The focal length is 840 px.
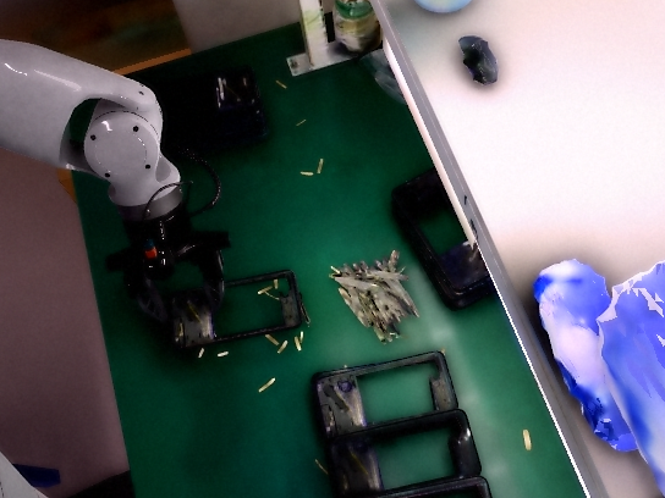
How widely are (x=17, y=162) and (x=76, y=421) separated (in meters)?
0.72

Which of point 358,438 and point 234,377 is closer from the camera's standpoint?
point 358,438

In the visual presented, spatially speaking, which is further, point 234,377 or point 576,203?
point 234,377

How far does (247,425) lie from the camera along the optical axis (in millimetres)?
1033

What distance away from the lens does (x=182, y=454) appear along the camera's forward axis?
1024 millimetres

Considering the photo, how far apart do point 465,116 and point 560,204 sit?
0.11 m

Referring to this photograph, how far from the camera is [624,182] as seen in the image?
0.66 meters

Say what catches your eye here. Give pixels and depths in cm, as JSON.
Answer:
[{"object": "white post", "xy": [303, 60], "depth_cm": 126.9}]

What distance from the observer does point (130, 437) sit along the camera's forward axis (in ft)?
3.41

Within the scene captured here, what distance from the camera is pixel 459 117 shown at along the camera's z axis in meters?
0.70

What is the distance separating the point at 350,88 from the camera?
1242 mm

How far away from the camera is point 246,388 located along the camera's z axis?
1054mm

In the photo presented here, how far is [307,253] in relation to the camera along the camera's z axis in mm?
1129

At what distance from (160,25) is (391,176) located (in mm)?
797

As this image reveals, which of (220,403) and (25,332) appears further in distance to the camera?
(25,332)

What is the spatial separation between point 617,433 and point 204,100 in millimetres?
852

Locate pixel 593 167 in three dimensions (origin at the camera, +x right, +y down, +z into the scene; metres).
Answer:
(0.206, -0.064, 0.664)

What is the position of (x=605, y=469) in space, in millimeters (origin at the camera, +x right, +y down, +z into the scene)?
(182, 147, 562)
